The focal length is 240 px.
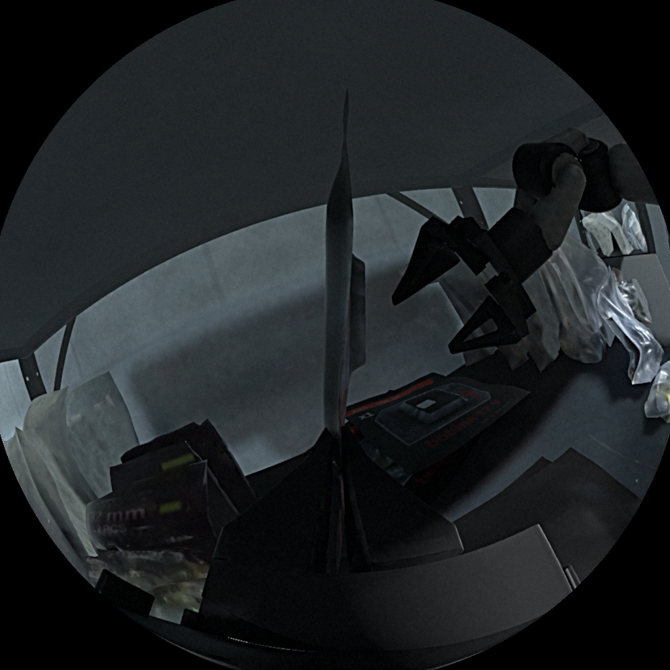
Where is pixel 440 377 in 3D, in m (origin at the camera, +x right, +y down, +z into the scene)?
(0.195, 0.078, 0.411)

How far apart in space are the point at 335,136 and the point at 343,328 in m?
0.241

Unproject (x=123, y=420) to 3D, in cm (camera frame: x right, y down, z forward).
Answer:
(-33.9, 13.7, 26.3)

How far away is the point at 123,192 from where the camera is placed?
5.12 inches

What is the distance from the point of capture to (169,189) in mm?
169

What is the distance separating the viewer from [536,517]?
84 mm

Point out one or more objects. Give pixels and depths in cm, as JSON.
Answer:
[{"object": "crumpled clear bag", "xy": [604, 299], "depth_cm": 17.9}]

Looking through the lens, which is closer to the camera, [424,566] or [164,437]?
[424,566]

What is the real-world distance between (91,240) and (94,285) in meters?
0.131

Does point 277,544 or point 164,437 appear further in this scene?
point 164,437

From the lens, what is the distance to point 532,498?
0.338 ft

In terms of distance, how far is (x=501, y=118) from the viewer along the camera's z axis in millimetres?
174

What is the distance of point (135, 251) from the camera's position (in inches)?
9.38

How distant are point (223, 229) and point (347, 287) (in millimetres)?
292

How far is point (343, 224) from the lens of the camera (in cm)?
8.5

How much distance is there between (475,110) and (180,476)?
0.465 metres

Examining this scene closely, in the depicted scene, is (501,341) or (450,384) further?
(450,384)

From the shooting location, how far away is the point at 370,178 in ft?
1.101
